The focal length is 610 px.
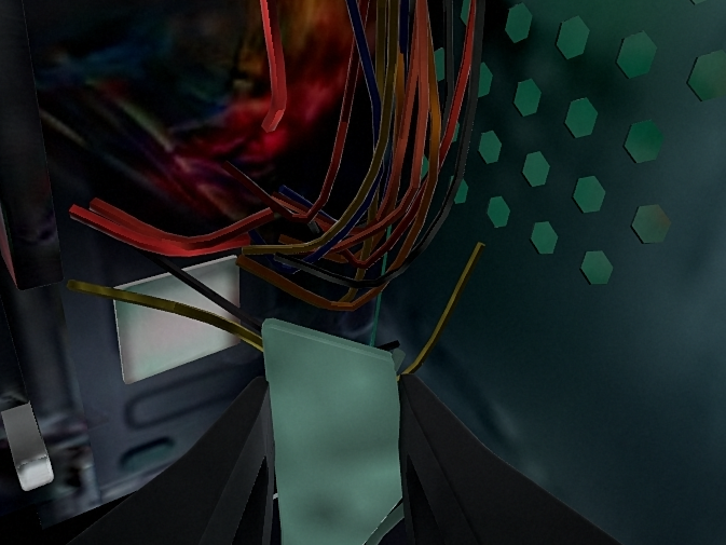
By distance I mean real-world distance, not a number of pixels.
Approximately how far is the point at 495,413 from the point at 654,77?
0.10 metres

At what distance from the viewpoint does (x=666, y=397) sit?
5.38 inches

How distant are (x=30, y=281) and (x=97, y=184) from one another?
34 millimetres

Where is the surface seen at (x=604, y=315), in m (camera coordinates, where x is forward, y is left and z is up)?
(0.145, -0.056, -0.010)

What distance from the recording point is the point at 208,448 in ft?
0.26

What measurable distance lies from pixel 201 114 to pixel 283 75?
2.15 inches

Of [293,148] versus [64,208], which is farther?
[293,148]

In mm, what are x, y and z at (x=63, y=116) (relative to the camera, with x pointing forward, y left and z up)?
(129, 65, 34)

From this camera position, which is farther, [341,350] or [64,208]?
[64,208]

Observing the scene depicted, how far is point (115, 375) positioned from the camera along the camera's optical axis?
0.17 meters

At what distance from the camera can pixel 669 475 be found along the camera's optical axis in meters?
0.14

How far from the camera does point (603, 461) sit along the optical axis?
0.15 m

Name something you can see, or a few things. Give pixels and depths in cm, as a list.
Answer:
- grey-green flat strip (341, 464): 11.9 cm

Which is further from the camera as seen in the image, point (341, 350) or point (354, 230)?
point (354, 230)

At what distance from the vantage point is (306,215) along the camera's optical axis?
133 millimetres

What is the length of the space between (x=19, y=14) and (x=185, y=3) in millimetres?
46

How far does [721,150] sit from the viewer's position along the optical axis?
117 millimetres

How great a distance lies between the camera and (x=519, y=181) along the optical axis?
0.16m
